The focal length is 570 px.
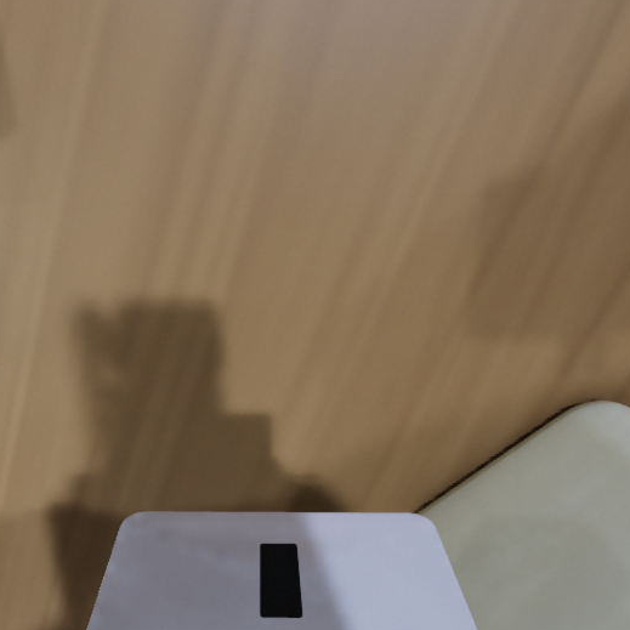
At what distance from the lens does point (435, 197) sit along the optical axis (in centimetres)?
21.3

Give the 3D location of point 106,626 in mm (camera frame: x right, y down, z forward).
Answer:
(-25, 37, 65)

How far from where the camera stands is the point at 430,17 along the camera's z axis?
0.193 metres

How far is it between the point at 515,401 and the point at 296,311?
10.1 centimetres

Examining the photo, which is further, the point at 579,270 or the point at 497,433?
the point at 497,433

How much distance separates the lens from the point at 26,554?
254 mm

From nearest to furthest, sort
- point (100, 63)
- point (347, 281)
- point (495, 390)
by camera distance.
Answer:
point (100, 63) → point (347, 281) → point (495, 390)

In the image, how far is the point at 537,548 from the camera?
20.3 cm

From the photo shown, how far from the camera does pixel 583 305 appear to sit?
0.767 ft

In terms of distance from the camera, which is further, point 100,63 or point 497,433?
point 497,433

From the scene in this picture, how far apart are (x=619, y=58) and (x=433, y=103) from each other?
0.061 m

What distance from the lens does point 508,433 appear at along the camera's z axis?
0.252 m

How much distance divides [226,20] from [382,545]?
0.171 metres

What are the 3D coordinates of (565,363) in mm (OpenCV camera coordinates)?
(101, 20, 242)

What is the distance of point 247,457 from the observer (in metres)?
0.245

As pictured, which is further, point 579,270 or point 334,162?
point 579,270

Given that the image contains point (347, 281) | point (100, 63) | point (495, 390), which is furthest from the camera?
point (495, 390)

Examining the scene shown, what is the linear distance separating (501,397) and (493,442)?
0.072 feet

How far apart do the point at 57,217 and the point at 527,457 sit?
0.206 metres

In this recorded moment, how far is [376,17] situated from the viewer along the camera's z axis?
191 millimetres

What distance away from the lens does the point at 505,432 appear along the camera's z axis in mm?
252

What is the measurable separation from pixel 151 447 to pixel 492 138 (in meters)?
0.180

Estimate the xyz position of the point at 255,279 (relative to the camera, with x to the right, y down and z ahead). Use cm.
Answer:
(-2.3, -1.3, 21.8)
